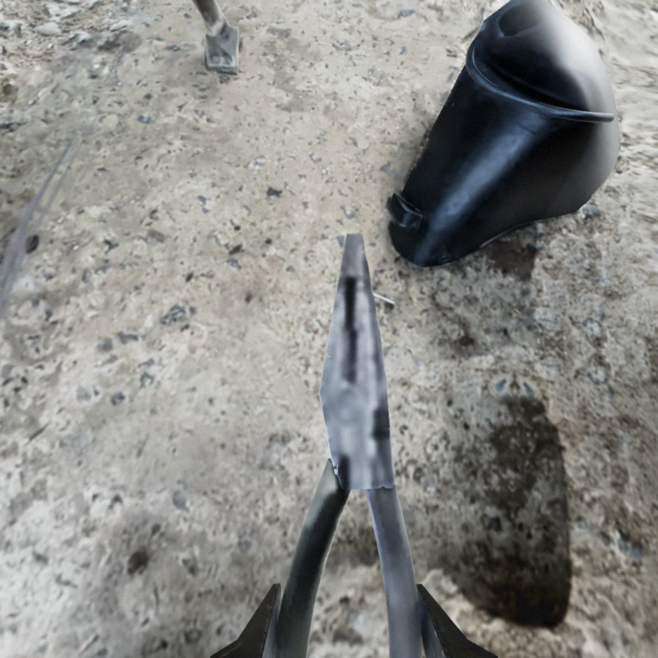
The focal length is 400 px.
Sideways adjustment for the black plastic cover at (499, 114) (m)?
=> right: 0.118 metres
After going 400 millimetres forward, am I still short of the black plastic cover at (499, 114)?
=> no
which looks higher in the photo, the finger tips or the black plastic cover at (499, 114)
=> the black plastic cover at (499, 114)
